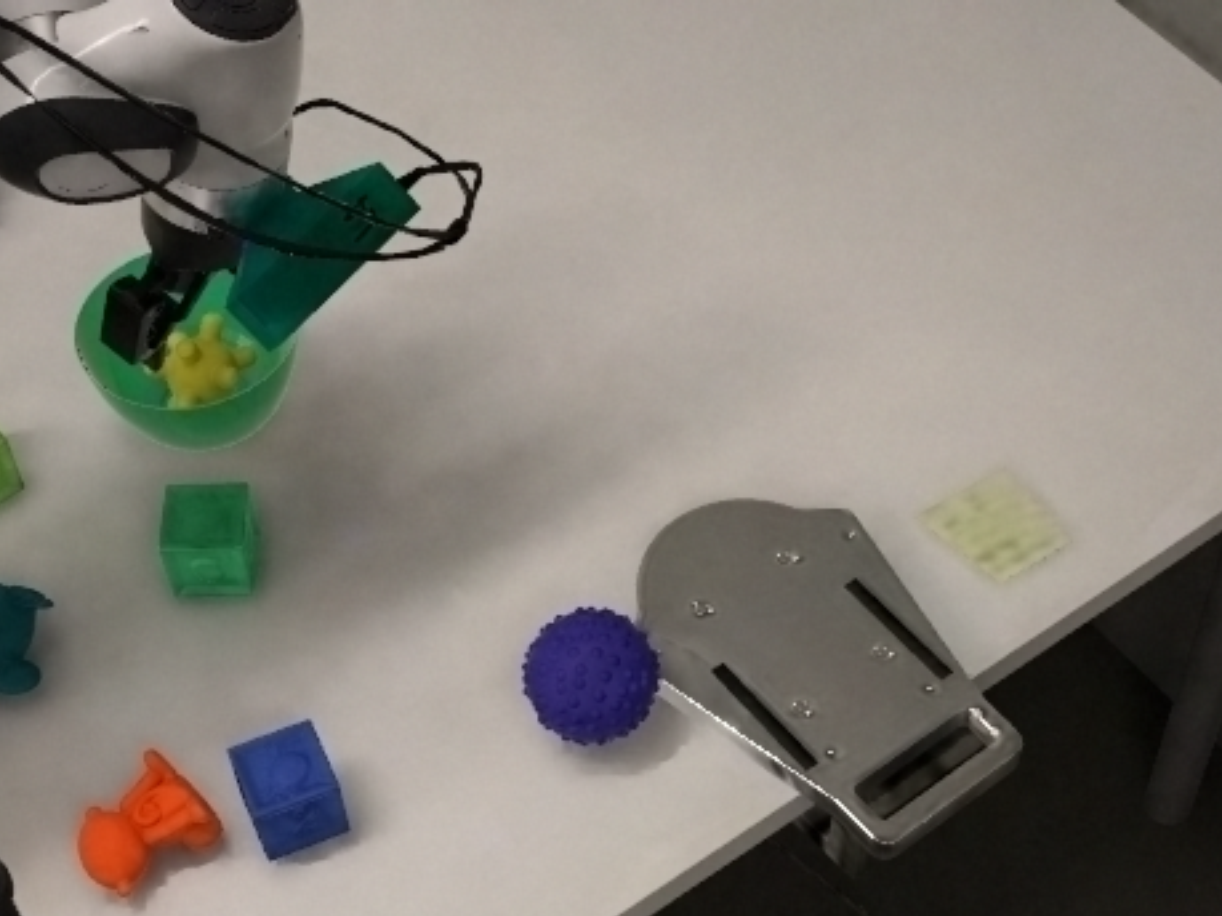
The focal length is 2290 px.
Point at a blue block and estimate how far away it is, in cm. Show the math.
Position in the image: (272, 770)
Edge pixels: (268, 732), (311, 846)
Size in pixels = √((311 − 268)² + (846 − 732)²) = 122 px
Actual size ≈ 7.5 cm
Depth = focal length × actual size ÷ size in pixels = 2290 × 7.5 ÷ 122 = 140.8 cm
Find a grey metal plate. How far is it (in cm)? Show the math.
Position in the image: (805, 690)
Edge pixels: (719, 737), (910, 595)
Size in pixels = √((910 − 719)² + (737 − 595)²) = 238 px
Actual size ≈ 16.2 cm
Depth = focal length × actual size ÷ size in pixels = 2290 × 16.2 ÷ 238 = 155.9 cm
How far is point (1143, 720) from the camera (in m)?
2.358
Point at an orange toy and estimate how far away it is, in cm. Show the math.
Position in the image: (195, 821)
Edge pixels: (95, 881), (191, 785)
Size in pixels = √((191 − 95)² + (881 − 785)²) = 136 px
Actual size ≈ 7.9 cm
Depth = focal length × actual size ÷ size in pixels = 2290 × 7.9 ÷ 136 = 133.0 cm
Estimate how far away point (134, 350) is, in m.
1.393
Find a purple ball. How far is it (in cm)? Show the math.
Position in the image: (600, 651)
Edge pixels: (543, 724), (638, 628)
Size in pixels = √((638 − 543)² + (724 − 628)²) = 135 px
Actual size ≈ 8.3 cm
Depth = focal length × actual size ÷ size in pixels = 2290 × 8.3 ÷ 135 = 140.8 cm
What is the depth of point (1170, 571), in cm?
225.1
